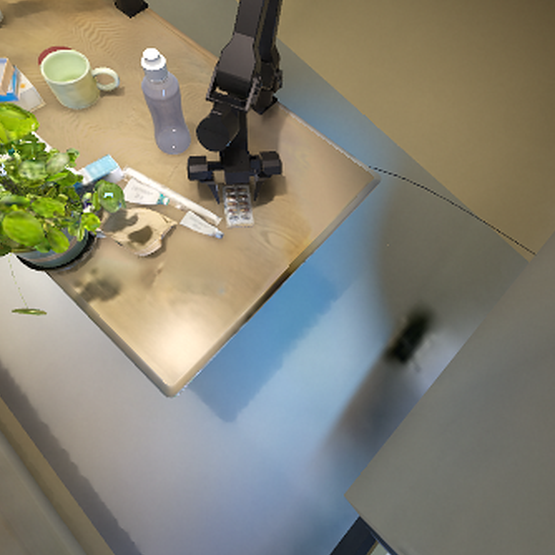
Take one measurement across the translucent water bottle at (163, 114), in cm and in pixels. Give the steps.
Physical size: about 6.4 cm
Opposite edges: (151, 118), (182, 110)
Apparent size = sqrt((182 - 151)^2 + (118 - 110)^2) = 32 px
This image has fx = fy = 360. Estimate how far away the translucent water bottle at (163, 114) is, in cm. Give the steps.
Distance from the camera = focal length * physical size / apparent size = 360 * 6.4 / 32 = 72.0 cm
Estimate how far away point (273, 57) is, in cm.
73.9
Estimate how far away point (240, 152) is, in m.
0.673
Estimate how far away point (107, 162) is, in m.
0.746
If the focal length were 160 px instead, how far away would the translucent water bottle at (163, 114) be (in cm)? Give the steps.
Distance from the camera = focal length * physical size / apparent size = 160 * 6.4 / 32 = 32.0 cm
